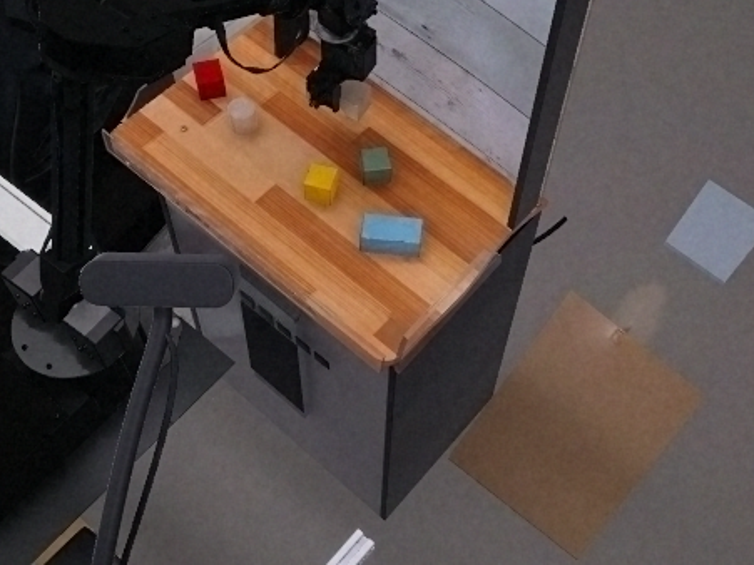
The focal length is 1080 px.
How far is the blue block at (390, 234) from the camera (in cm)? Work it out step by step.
True size ≈ 5.9 cm
Edge pixels: (361, 232), (421, 238)
Apparent size = √((421 − 361)² + (238 − 232)²) = 60 px
Distance = focal length × true size / apparent size = 1080 × 5.9 / 60 = 106.2 cm
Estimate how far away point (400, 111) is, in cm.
118.8
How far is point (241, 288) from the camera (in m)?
1.172
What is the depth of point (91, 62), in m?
0.712
